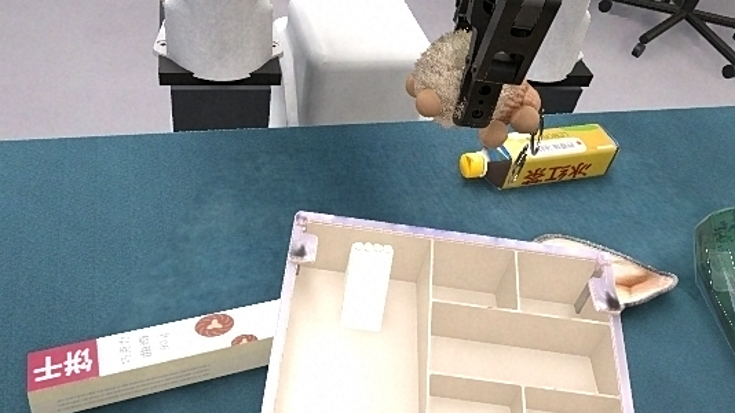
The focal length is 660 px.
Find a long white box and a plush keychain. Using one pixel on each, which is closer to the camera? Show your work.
Long white box: at (114, 371), depth ≈ 55.3 cm
Plush keychain: at (443, 57), depth ≈ 37.8 cm
Comparison: 37.8 < 55.3
Closer to the camera: plush keychain
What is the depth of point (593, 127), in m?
0.888
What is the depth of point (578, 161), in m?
0.859
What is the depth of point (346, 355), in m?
0.412
